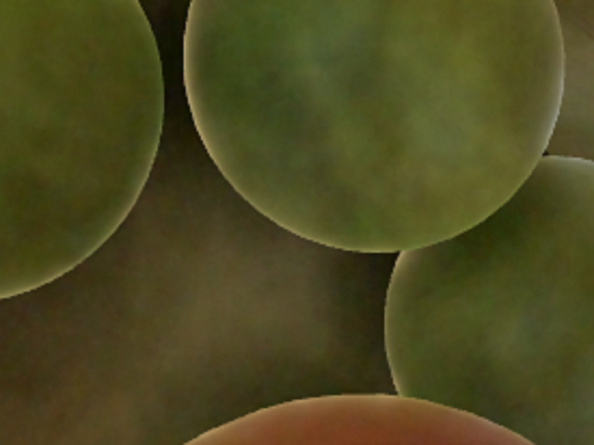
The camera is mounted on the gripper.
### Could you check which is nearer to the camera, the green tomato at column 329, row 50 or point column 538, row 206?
The green tomato at column 329, row 50

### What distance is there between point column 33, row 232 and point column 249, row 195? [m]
0.026 meters

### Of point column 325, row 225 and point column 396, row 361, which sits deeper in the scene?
Point column 396, row 361

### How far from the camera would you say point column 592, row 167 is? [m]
0.132 meters

